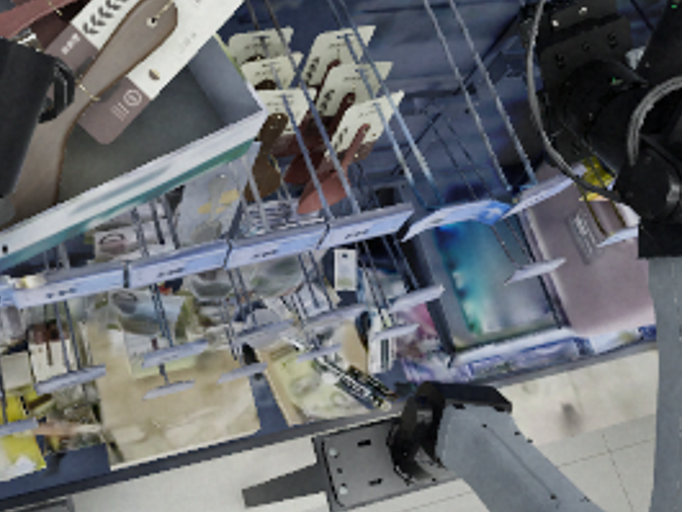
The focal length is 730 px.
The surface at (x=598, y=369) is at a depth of 2.05 meters.
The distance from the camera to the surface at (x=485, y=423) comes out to 0.64 meters.
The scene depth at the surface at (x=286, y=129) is 0.80 meters.
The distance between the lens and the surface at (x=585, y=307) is 1.47 meters.
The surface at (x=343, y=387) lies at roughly 1.64 meters from the camera.
